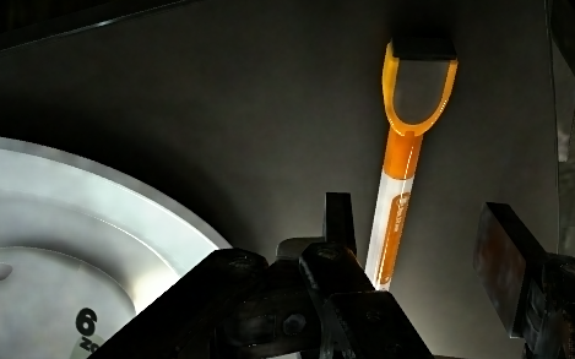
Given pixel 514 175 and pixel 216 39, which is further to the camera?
pixel 514 175

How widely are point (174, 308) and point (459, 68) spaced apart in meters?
0.107

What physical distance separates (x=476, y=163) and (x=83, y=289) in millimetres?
151

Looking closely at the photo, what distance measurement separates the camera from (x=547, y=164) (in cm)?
18.3

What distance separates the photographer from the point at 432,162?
0.607ft

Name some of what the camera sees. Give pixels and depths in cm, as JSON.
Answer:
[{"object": "marker", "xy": [384, 234], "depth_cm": 19.5}]

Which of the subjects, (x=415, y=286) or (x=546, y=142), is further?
(x=415, y=286)

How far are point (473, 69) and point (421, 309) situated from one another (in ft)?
0.396

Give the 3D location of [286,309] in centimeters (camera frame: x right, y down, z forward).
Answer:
(0.0, 2.7, 11.8)

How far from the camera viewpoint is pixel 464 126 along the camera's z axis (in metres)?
0.174

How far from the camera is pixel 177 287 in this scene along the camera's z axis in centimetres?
10.7

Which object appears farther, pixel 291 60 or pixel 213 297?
pixel 291 60

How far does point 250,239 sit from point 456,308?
0.314ft

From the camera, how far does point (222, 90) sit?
6.71 inches

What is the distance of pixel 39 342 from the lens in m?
0.190

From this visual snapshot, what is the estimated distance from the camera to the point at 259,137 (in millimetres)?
182

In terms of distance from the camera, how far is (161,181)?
19.9 centimetres

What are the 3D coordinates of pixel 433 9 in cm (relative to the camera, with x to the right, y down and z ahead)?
(3.9, -4.6, 14.8)
